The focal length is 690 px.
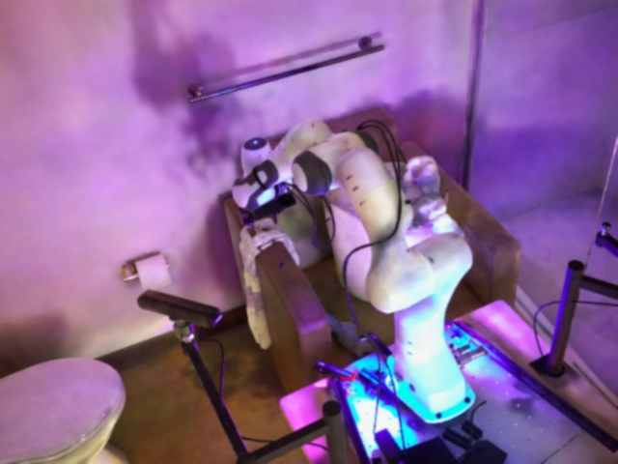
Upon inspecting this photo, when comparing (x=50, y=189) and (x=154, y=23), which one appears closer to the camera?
(x=154, y=23)

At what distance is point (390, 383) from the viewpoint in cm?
165.8

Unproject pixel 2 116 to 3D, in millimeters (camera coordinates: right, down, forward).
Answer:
(-907, -341, 2042)

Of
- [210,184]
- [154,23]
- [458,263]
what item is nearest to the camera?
[458,263]

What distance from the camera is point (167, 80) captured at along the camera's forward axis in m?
2.185

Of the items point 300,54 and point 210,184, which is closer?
point 300,54

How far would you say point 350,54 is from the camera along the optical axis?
2.314m

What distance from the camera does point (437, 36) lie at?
2501 millimetres

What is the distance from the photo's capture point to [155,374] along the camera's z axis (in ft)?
9.127

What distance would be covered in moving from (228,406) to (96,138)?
1.115 metres

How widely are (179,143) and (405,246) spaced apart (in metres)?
1.147

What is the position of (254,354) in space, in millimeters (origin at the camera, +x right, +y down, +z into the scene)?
(-222, 497, 2812)

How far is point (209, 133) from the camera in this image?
235.5cm

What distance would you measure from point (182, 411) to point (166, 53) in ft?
4.368

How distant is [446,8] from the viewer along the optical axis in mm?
2447

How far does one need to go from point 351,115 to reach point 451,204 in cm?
50.3

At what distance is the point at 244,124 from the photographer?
2.389m
